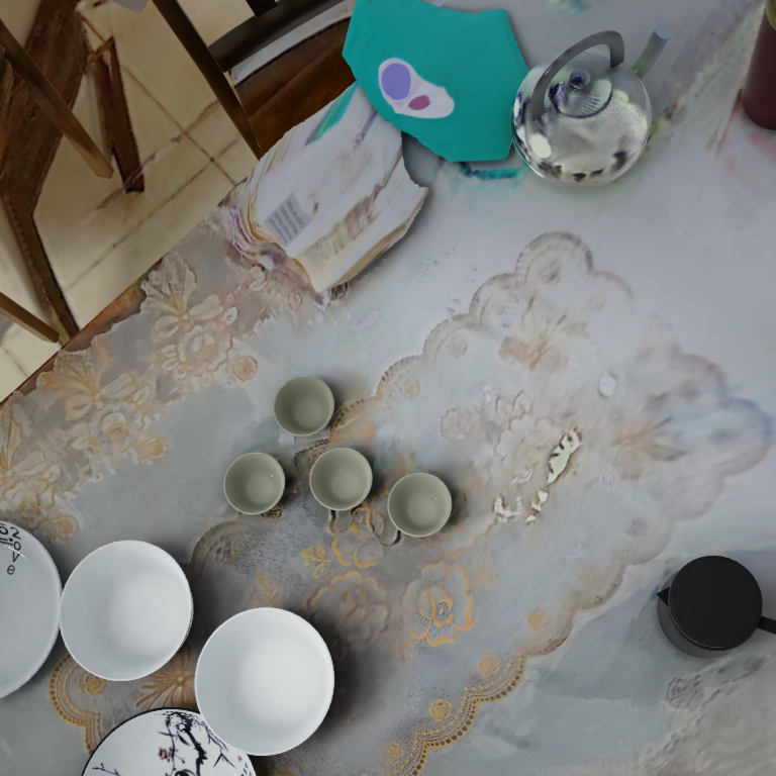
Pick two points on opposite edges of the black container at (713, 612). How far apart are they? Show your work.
Actual span ~ 8.6 cm
Edges: (691, 560), (730, 652)
Apparent span = sqrt((730 - 691)**2 + (652 - 560)**2) = 100 px
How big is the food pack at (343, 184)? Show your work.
Actual span ~ 20.7 cm
Edges: (260, 268), (399, 129)
Apparent span = sqrt((399 - 260)**2 + (268 - 129)**2) = 197 px
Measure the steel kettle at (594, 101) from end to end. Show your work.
Actual span ~ 13.0 cm
Edges: (521, 84), (651, 115)
Apparent span = sqrt((651 - 521)**2 + (115 - 84)**2) = 134 px
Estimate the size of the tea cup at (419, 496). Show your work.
Actual span ~ 6.1 cm
Edges: (419, 472), (419, 536)
Apparent span = 536 - 472 = 64 px
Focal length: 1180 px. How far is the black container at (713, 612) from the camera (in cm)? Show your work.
Distance from the camera = focal length * actual span / apparent span = 1180 * 8.6 / 100 = 101.5 cm
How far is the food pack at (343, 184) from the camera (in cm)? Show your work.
Distance from the camera = focal length * actual span / apparent span = 1180 * 20.7 / 197 = 124.0 cm
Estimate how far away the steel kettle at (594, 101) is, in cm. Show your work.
Distance from the camera = focal length * actual span / apparent span = 1180 * 13.0 / 134 = 114.5 cm
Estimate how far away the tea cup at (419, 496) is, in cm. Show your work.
Distance from the camera = focal length * actual span / apparent span = 1180 * 6.1 / 64 = 112.5 cm
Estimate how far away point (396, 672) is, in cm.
111.7
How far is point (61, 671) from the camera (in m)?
1.168
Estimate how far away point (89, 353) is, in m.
1.249
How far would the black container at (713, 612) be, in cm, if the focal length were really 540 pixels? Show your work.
Distance from the camera = focal length * actual span / apparent span = 540 * 8.6 / 100 = 46.4 cm
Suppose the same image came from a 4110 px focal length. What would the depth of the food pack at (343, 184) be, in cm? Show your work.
Distance from the camera = focal length * actual span / apparent span = 4110 * 20.7 / 197 = 431.9 cm
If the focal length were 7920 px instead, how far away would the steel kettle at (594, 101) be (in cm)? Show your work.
Distance from the camera = focal length * actual span / apparent span = 7920 * 13.0 / 134 = 768.4 cm
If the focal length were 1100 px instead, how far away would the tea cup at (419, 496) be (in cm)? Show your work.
Distance from the camera = focal length * actual span / apparent span = 1100 * 6.1 / 64 = 104.8 cm
